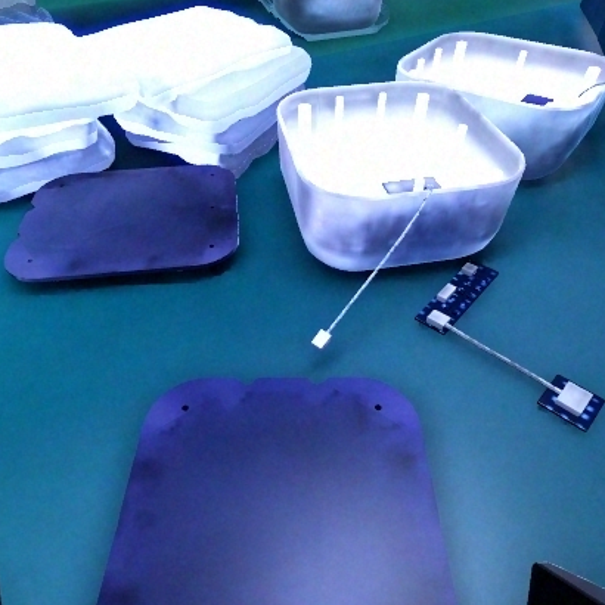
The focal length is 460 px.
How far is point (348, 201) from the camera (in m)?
0.16
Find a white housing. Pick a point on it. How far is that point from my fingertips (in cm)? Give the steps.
Where the fingertips would meet: at (264, 591), depth ≈ 8.6 cm
White housing: at (428, 201), depth ≈ 16.6 cm
Forward = object depth − fingertip depth = 16.6 − 8.6 = 8.0 cm
Right of the fingertips ≈ 5.4 cm
Down from the fingertips ≈ -9.7 cm
Total distance = √(forward² + right² + down²) = √(8.0² + 5.4² + (-9.7)²) = 13.7 cm
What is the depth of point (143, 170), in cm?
24.1
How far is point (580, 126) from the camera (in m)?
0.22
